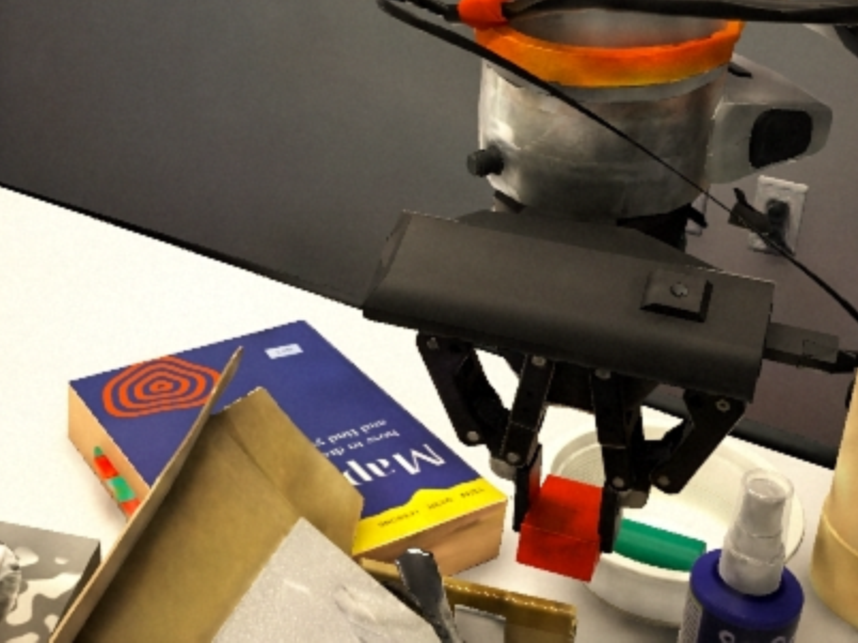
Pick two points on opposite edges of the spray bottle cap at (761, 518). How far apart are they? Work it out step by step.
True size ≈ 4.2 cm
Edges: (751, 561), (773, 470)
Size in the image = √((773 - 751)² + (561 - 470)²) = 94 px
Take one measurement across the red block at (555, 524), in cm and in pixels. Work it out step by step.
True size ≈ 3.3 cm
Edges: (525, 517), (601, 536)
Size in the image = √((601 - 525)² + (536 - 517)²) = 78 px
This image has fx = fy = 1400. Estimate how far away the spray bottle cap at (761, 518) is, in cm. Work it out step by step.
Depth = focal length · true size / size in the image = 1400 · 4.2 / 94 = 62.6 cm
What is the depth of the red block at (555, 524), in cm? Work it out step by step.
Depth = focal length · true size / size in the image = 1400 · 3.3 / 78 = 59.2 cm
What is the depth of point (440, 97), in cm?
228.4
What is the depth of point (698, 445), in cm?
55.6
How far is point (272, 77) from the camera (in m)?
2.45
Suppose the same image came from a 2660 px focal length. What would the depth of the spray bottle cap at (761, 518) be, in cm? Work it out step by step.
Depth = focal length · true size / size in the image = 2660 · 4.2 / 94 = 118.9 cm
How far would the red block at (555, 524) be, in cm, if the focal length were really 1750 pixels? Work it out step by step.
Depth = focal length · true size / size in the image = 1750 · 3.3 / 78 = 74.0 cm
